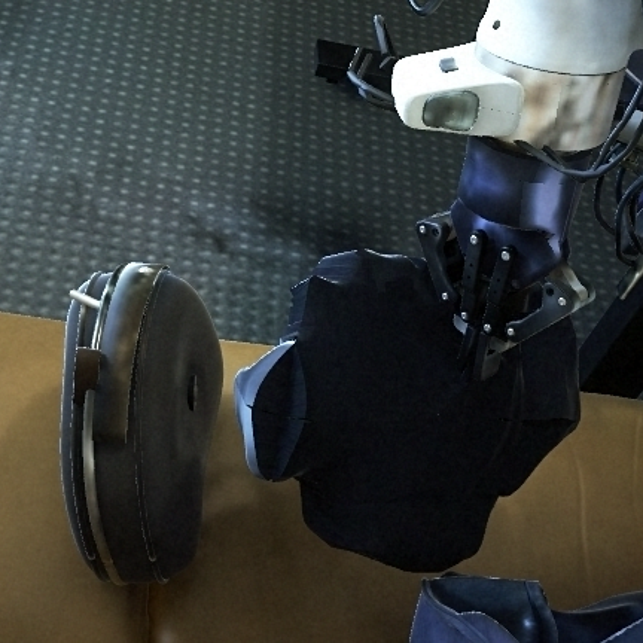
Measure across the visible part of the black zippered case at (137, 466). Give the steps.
Real size ~ 23.0 cm
Endpoints: (131, 583), (149, 263)
Size in pixels = sqrt((149 - 131)**2 + (583 - 263)**2) = 321 px
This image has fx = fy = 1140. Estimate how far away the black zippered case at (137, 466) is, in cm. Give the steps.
Distance from the camera = focal length * real size / size in pixels = 1140 * 23.0 / 321 = 81.7 cm
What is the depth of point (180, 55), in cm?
201.4
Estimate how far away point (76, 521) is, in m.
0.783
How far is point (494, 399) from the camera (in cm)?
80.3
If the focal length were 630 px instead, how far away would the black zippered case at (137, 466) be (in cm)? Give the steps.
Distance from the camera = focal length * real size / size in pixels = 630 * 23.0 / 321 = 45.1 cm
